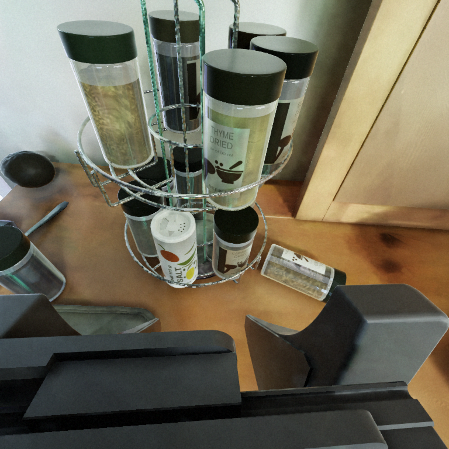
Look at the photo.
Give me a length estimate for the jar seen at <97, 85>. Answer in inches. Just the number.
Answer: 2.9
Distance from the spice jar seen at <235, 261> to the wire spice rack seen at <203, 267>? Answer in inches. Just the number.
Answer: 2.7
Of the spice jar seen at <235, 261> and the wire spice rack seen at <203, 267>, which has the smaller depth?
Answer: spice jar
